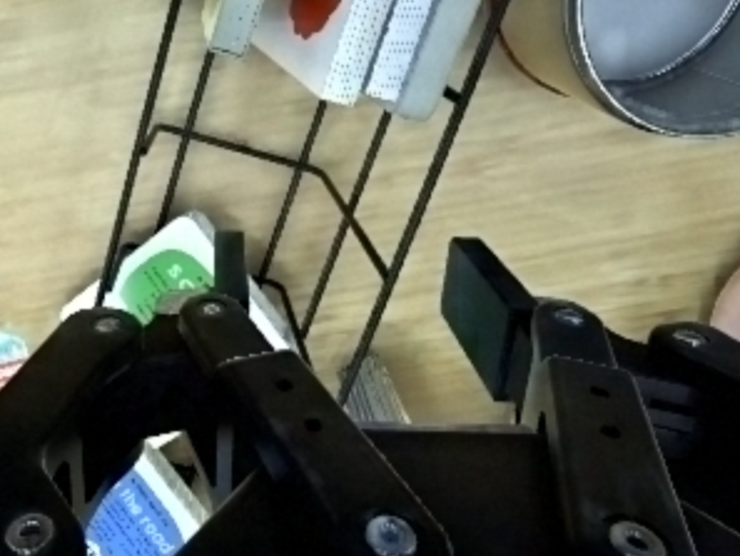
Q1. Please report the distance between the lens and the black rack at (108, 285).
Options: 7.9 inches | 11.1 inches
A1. 11.1 inches

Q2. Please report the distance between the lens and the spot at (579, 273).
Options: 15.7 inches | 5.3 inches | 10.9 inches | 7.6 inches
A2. 15.7 inches

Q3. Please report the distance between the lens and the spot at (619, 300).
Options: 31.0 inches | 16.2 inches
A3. 16.2 inches

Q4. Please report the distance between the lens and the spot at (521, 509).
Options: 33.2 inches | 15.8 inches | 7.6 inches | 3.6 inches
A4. 3.6 inches

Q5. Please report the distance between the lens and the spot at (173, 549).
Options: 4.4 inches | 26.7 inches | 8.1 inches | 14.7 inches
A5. 14.7 inches

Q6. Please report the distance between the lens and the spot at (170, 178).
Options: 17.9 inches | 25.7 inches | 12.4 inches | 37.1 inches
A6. 12.4 inches

